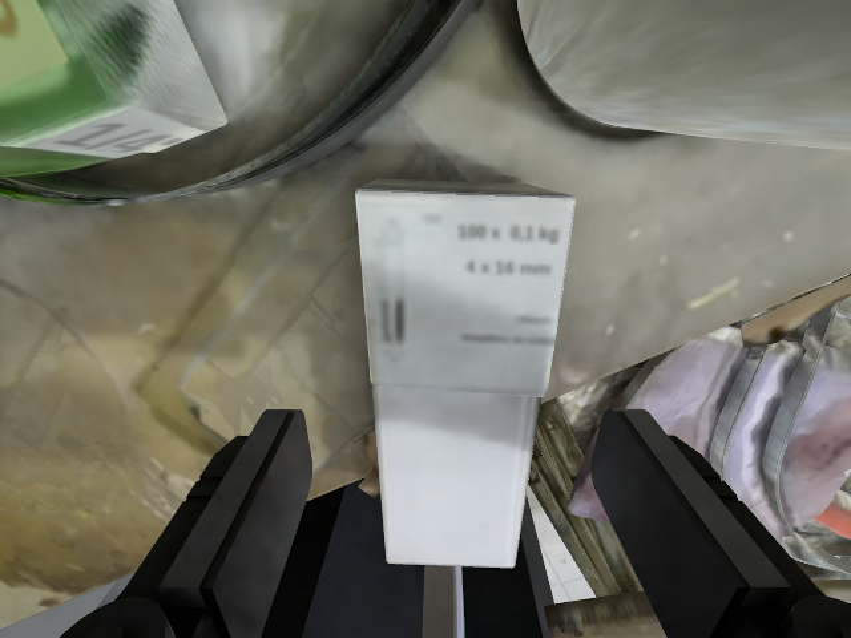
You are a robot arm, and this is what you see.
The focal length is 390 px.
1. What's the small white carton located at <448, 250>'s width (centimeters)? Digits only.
3.8
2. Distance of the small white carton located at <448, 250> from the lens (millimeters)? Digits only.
73
